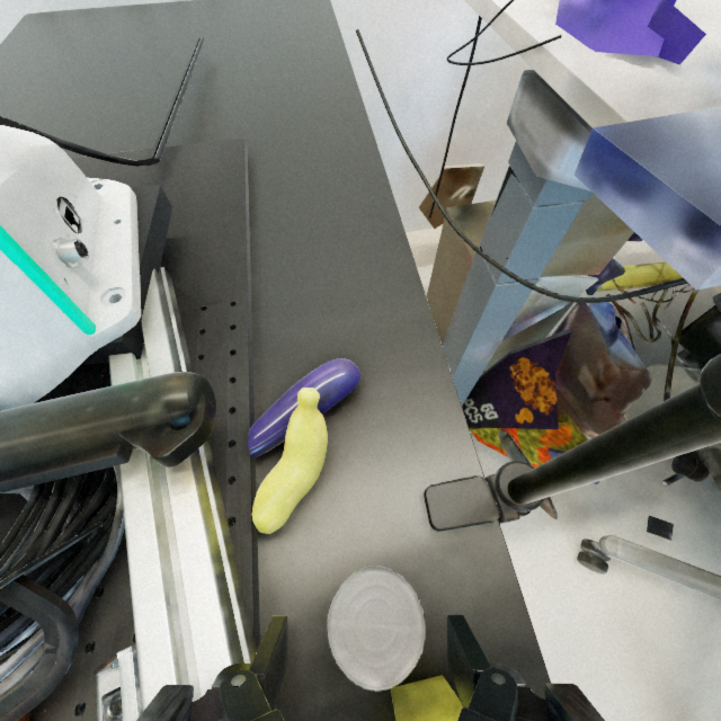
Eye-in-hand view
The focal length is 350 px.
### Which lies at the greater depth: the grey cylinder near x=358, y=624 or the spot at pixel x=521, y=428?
spot at pixel x=521, y=428

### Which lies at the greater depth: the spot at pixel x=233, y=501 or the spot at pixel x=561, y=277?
spot at pixel x=561, y=277

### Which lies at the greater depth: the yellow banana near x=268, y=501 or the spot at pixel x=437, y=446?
spot at pixel x=437, y=446

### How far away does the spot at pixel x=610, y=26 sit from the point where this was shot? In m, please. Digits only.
0.327

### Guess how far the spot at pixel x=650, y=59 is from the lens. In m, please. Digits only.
0.316

